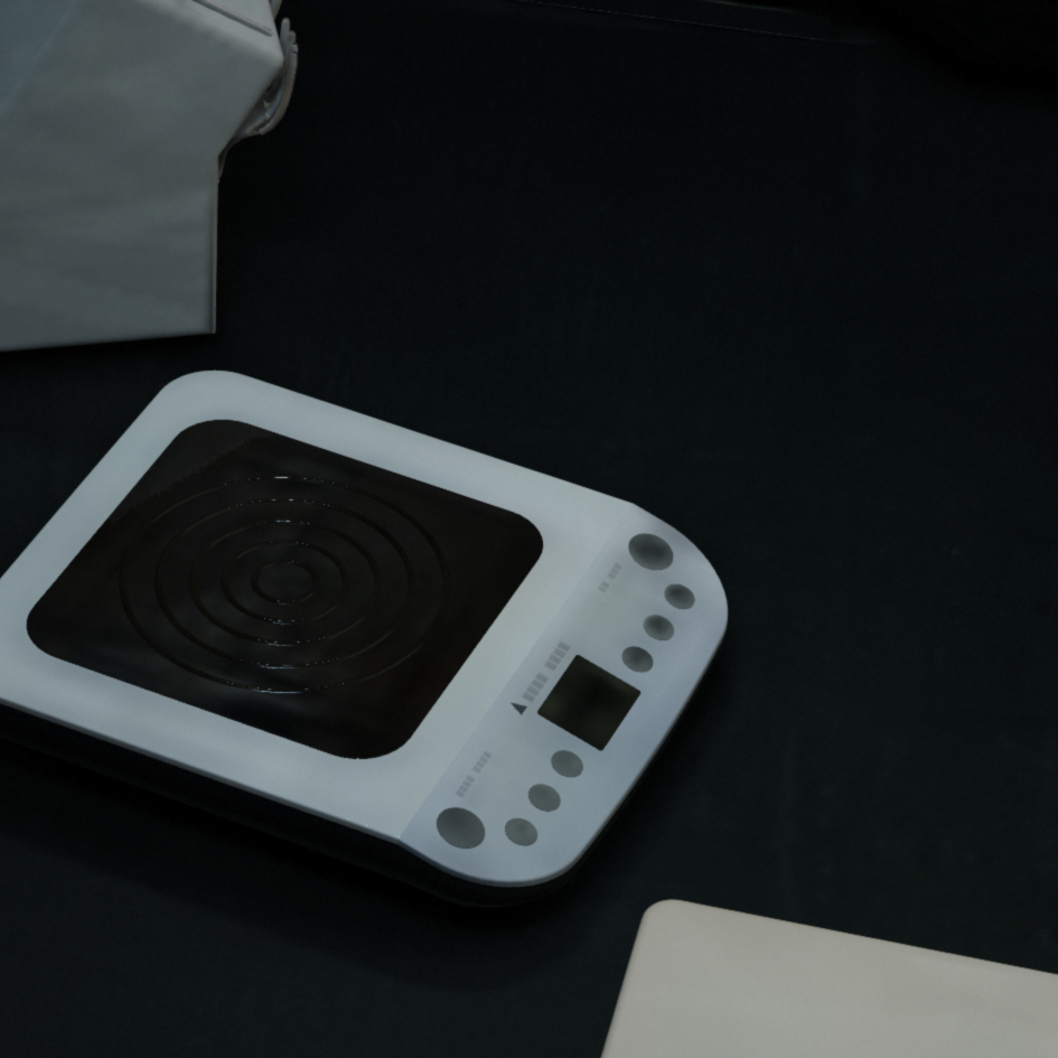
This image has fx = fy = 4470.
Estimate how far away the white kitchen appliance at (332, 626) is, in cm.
125.4
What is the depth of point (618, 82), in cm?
146.9
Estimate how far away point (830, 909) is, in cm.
118.8
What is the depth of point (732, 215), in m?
1.417
